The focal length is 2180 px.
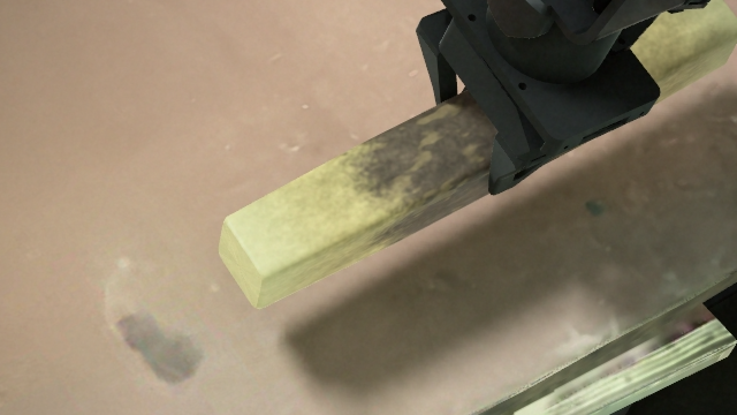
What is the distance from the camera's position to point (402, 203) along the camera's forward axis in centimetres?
100.3

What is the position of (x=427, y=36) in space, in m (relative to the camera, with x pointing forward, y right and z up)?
(0.995, 0.027, 0.078)

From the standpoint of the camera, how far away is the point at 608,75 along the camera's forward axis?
3.195ft

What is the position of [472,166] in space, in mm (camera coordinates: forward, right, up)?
(1017, 49, 19)

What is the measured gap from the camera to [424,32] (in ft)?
3.267

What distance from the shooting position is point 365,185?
100.4 centimetres

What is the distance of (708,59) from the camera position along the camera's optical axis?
1080mm

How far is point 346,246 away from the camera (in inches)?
39.30

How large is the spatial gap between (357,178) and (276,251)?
0.054m

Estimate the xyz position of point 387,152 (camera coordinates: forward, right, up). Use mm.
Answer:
(1014, 9, 25)

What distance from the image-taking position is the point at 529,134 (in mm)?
965

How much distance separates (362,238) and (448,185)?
48mm

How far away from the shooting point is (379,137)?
1017mm

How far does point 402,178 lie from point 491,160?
0.042 m

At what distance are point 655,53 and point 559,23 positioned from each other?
0.153 meters

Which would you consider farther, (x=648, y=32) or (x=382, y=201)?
(x=648, y=32)

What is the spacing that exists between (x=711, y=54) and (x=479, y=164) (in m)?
0.142

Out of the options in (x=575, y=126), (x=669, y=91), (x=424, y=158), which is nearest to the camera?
(x=575, y=126)

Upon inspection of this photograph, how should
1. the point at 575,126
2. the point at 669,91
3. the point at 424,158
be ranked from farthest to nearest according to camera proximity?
the point at 669,91 > the point at 424,158 > the point at 575,126

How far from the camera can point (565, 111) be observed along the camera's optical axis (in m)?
0.956

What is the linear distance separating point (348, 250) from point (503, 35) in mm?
127

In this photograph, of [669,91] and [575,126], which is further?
[669,91]

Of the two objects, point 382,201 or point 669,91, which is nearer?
point 382,201
